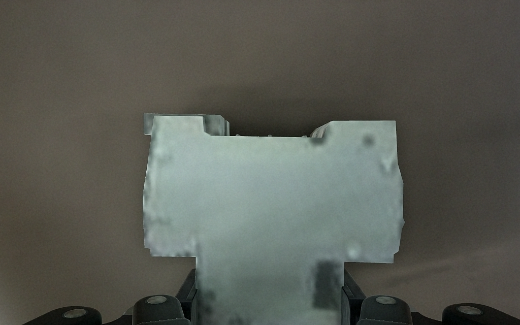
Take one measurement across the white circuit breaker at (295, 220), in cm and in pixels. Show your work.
Real size ≈ 7.9 cm
Endpoints: (143, 218), (404, 222)
Size in pixels = sqrt((404 - 143)^2 + (222 - 218)^2) = 261 px
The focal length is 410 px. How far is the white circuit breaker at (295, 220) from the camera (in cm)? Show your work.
Distance from the camera = focal length * real size / size in pixels = 410 * 7.9 / 261 = 12.4 cm
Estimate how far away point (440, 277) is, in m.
0.163
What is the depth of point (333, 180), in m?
0.122
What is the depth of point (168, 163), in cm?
12.2
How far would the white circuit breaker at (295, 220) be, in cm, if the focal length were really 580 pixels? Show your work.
Distance from the camera = focal length * real size / size in pixels = 580 * 7.9 / 261 = 17.6 cm
